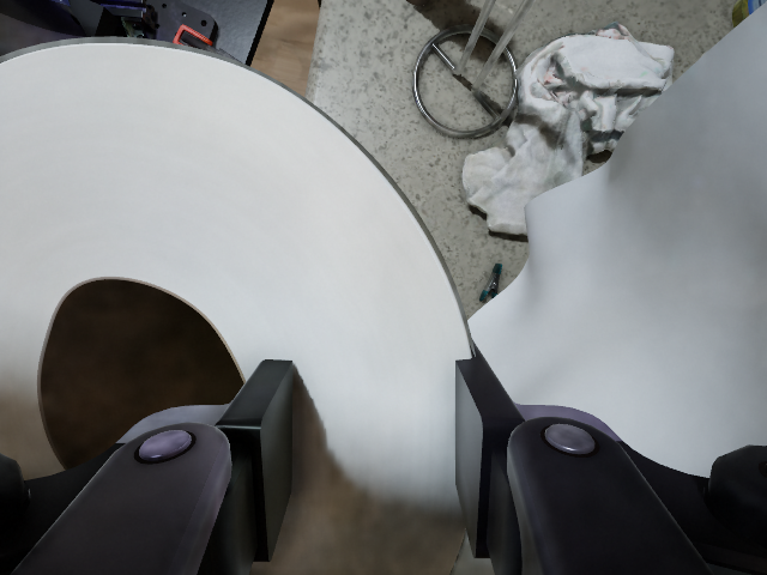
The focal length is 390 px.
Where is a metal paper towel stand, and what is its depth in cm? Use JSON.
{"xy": [471, 42], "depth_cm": 40.6}
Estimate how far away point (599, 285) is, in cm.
18.9
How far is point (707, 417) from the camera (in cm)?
10.1
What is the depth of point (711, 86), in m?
0.101
